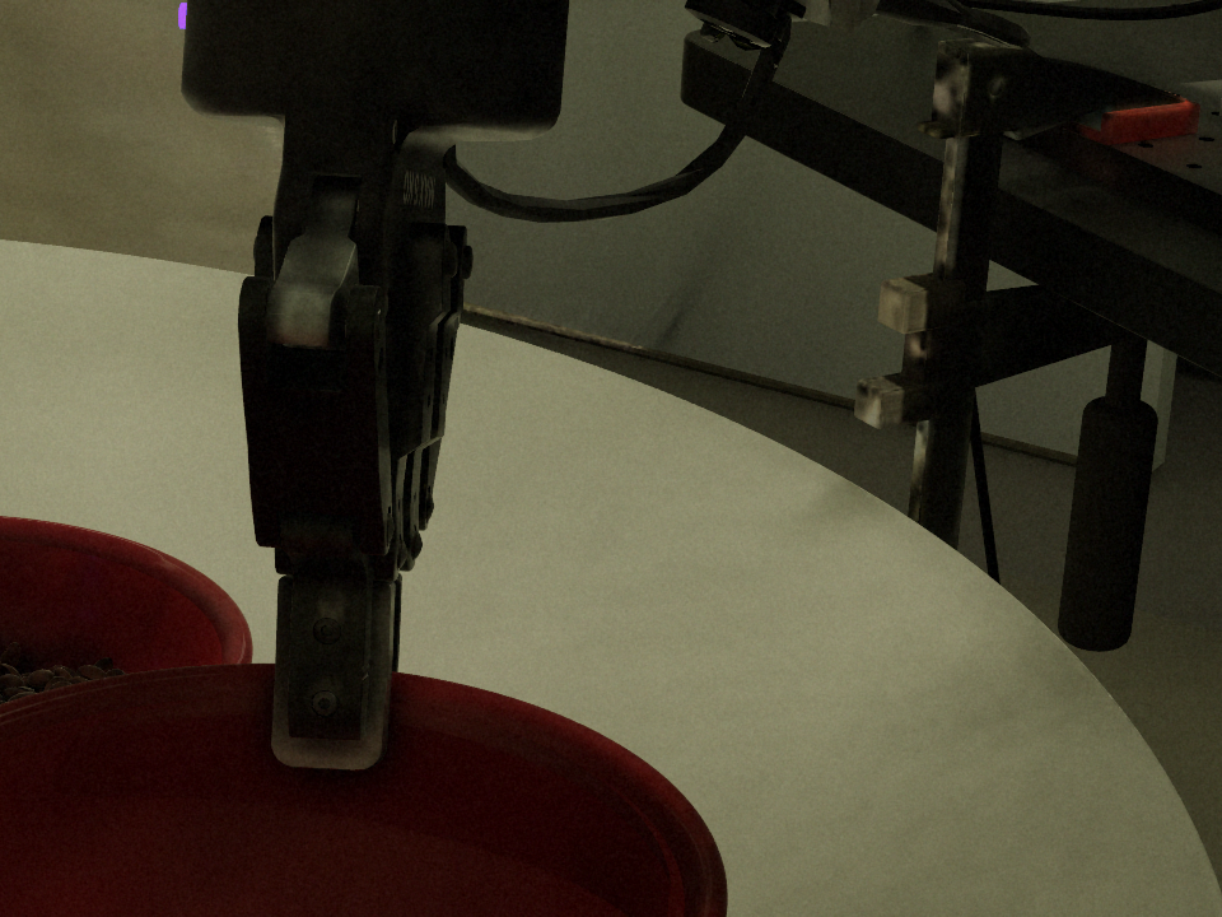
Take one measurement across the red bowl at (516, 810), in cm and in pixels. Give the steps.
Actual size ≈ 11.3 cm
Edges: (105, 721), (656, 840)
Apparent size = sqrt((656 - 105)^2 + (840 - 721)^2) = 564 px
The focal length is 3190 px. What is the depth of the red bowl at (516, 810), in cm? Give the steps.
Distance = focal length * actual size / apparent size = 3190 * 11.3 / 564 = 63.9 cm
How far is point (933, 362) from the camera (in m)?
1.04
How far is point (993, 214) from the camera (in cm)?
103.6
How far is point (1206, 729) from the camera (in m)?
2.55
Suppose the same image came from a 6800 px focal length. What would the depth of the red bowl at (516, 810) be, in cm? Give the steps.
Distance = focal length * actual size / apparent size = 6800 * 11.3 / 564 = 136.2 cm
